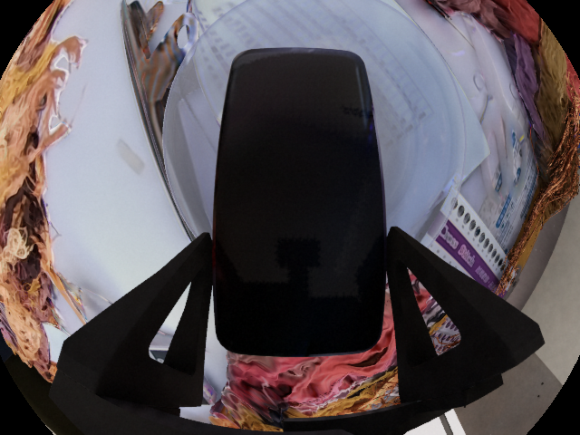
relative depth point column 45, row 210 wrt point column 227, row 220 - 9.2 cm
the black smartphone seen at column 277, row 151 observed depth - 10.1 cm
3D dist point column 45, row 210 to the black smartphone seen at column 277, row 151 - 38.3 cm
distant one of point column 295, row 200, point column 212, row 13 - Point column 212, row 13
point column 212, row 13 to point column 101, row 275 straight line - 33.0 cm
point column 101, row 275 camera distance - 21.5 cm
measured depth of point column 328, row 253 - 9.6 cm
